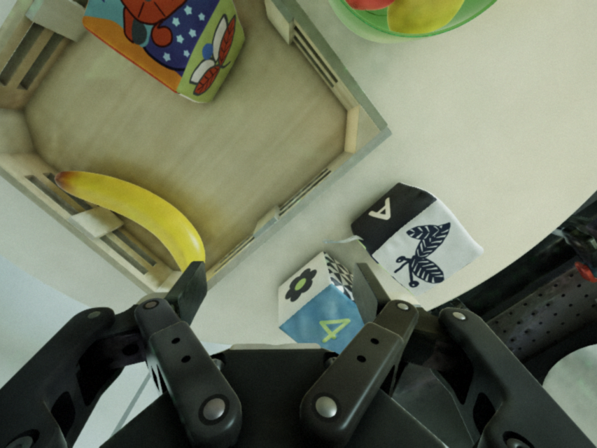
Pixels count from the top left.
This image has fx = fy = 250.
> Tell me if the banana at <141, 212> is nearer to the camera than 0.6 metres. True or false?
true
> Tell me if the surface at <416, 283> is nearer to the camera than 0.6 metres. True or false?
true
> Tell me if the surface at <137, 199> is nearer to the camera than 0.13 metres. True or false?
false
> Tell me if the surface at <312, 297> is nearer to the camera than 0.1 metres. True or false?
false
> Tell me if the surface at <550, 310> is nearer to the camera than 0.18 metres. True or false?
false
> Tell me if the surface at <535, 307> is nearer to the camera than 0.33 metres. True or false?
false
